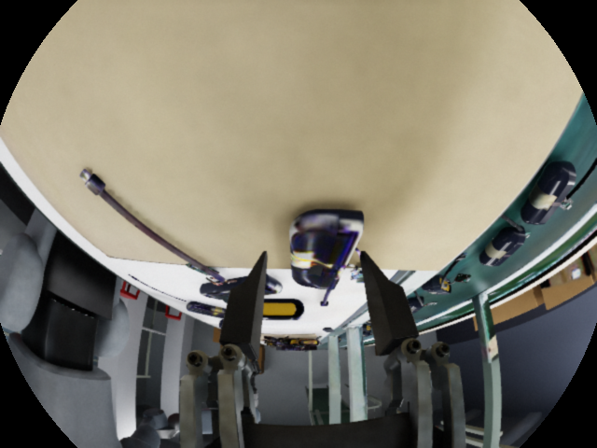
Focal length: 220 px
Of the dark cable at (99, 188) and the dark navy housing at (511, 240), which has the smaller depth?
The dark cable.
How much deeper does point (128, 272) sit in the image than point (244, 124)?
6.1 inches.
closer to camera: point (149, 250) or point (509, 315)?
Point (149, 250).
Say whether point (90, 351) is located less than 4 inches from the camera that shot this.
No.
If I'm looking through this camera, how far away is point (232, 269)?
7.7 inches.
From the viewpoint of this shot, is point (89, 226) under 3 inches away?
No.
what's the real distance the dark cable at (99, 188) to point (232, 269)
5.4 inches.
